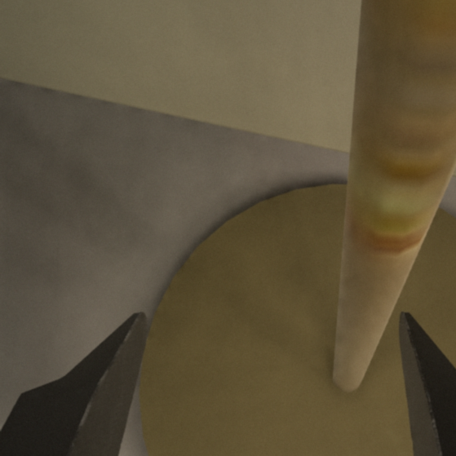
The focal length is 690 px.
Pointing the fingers straight at the surface at (222,346) calls for a shift of 2.1 inches left and 8.1 inches down.
The sideways and vertical offset from the gripper's axis to the surface at (300,345) is 0.0 inches right and 8.0 inches down.
The remaining forward travel before the fingers are even with the surface at (222,346) is 9.9 inches.
The arm's lateral step to align the jaws with the surface at (364,267) is 0.8 inches right.
The z-distance from the camera to the surface at (300,345) is 18.3 inches.
